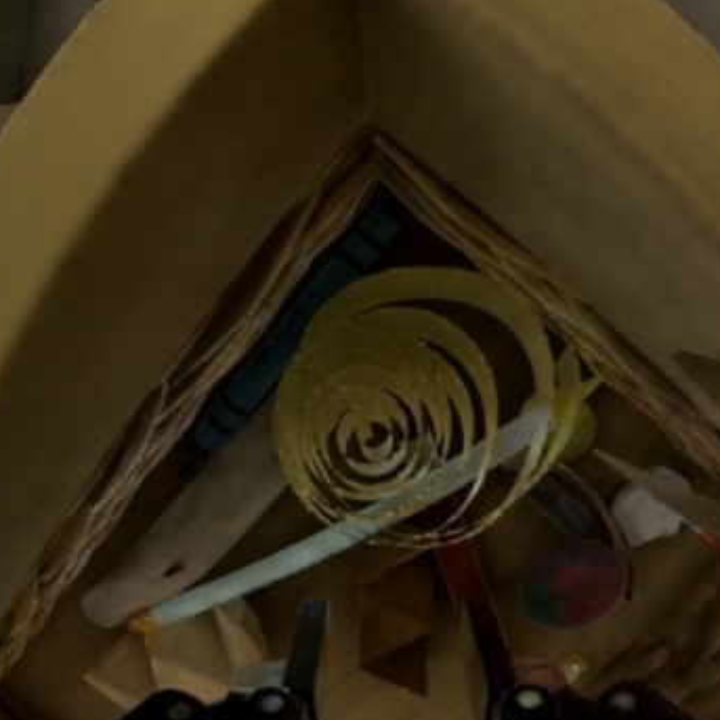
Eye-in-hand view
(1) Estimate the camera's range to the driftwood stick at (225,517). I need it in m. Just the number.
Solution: 0.134
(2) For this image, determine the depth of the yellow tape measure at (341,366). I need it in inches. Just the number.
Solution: 4.6
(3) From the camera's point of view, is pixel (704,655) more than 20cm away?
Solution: no
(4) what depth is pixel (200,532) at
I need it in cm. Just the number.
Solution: 13.4
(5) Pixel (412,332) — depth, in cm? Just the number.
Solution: 12.6
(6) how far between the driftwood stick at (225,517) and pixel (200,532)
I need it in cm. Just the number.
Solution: 0.9
